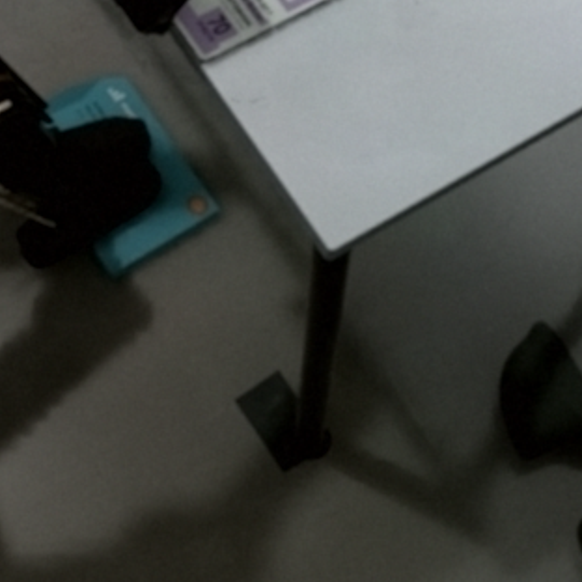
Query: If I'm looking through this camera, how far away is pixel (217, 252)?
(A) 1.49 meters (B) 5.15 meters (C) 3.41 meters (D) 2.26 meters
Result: D
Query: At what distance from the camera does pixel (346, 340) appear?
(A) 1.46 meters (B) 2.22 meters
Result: B
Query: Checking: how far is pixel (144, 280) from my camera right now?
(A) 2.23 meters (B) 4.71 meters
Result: A
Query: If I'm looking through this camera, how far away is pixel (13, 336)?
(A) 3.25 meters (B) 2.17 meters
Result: B
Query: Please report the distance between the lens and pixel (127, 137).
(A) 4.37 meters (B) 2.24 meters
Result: B
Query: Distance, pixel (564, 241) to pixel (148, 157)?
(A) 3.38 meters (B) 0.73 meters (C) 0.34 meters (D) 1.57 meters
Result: B
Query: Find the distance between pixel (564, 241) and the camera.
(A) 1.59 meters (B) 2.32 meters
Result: B
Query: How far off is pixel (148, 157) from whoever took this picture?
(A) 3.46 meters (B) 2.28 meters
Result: B
